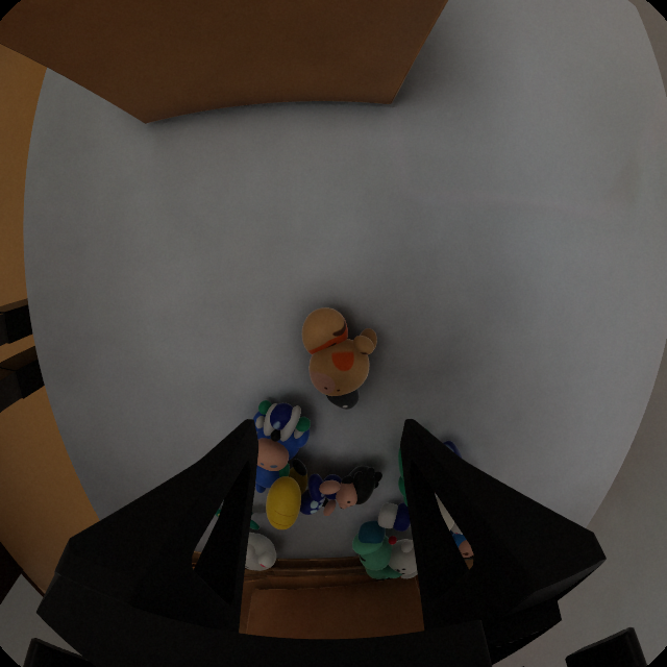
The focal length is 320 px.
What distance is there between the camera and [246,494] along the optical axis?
0.09 metres

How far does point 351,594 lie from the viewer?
0.22 metres

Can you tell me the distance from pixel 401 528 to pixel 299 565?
0.377 ft

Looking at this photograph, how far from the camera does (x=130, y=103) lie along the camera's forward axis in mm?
110

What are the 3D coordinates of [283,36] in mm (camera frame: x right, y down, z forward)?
(-19, -113, 81)

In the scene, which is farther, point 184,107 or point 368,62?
point 184,107

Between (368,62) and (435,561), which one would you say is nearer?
(435,561)

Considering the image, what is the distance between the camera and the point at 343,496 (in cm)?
18.6

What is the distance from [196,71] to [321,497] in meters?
0.24

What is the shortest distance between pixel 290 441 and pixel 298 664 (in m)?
0.17

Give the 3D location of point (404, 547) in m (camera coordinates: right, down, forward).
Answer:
(0.057, 0.170, 0.206)

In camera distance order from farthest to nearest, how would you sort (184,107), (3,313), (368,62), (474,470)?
(3,313)
(184,107)
(368,62)
(474,470)

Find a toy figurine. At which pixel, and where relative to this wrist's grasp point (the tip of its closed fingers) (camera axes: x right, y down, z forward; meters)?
(348, 489), offset (0.011, 0.066, 0.079)

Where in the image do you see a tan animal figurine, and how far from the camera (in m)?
(347, 356), 0.158 m

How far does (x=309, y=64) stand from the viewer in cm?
10.3

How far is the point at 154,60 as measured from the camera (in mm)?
80

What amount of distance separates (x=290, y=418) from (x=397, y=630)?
20.8 centimetres

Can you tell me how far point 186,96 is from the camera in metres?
0.12

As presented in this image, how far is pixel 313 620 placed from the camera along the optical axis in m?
0.19
